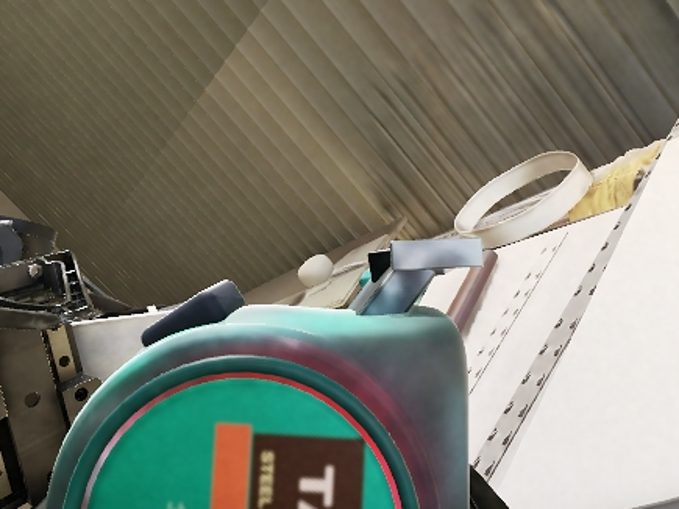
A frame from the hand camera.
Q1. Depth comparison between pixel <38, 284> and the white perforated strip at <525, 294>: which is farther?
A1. the white perforated strip at <525, 294>

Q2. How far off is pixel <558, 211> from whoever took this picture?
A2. 0.870 m

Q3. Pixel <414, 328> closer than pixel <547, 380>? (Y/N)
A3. Y

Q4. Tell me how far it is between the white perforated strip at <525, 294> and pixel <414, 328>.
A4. 0.431 m

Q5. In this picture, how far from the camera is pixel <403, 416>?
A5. 0.074 m

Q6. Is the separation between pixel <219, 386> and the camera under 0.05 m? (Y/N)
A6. N

